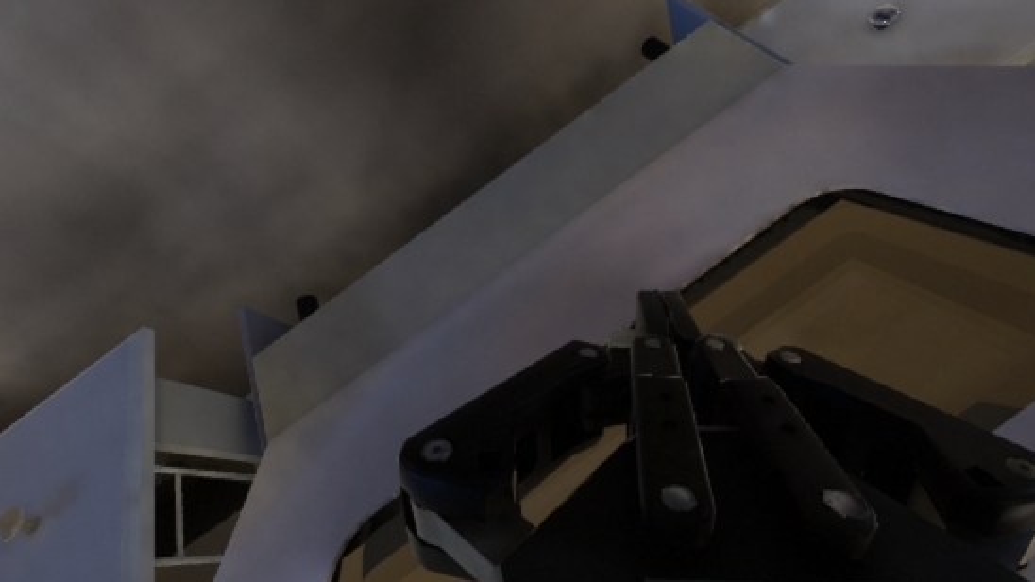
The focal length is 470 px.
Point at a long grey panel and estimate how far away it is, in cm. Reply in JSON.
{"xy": [284, 382], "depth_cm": 55.8}
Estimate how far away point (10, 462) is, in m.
0.496
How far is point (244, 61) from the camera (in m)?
0.495
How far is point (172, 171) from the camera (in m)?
0.532
